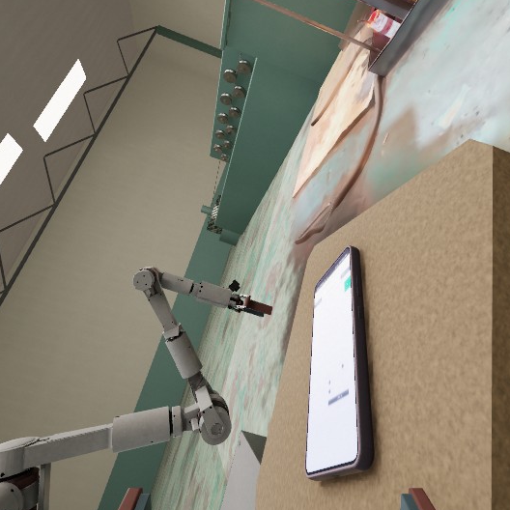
**what move, relative to the hand itself, reaches the smartphone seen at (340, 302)
Use centimeters.**
right by 6.2, up by 0.9, forward by 15.4

**What lateral and vertical jog brings the TCP onto the line toward point (504, 203)? Use centimeters.**
right by 11.8, up by 9.7

**Along the hand's own axes, what displacement gets it to point (447, 247)? Use centimeters.**
right by 10.0, up by 7.1, forward by 7.4

**i need the depth for point (298, 322)
Use centimeters.**
39.1

**What's the forward offset of point (504, 203) from the fingertips along the tool axis? Use centimeters.**
5.8

